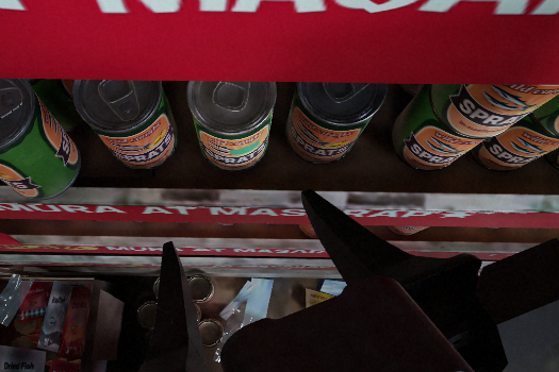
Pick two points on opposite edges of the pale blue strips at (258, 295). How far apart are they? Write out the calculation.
Real size ≈ 9.4 cm
Opposite edges: (254, 316), (262, 278)
Apparent size = √((262 − 254)² + (316 − 278)²) = 39 px
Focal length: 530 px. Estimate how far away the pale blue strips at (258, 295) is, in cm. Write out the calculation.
Depth = focal length × real size / apparent size = 530 × 9.4 / 39 = 127.7 cm
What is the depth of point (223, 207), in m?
0.365
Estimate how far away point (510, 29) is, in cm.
12.0
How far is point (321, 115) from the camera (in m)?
0.314
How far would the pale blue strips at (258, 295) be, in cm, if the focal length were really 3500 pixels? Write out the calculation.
Depth = focal length × real size / apparent size = 3500 × 9.4 / 39 = 843.6 cm
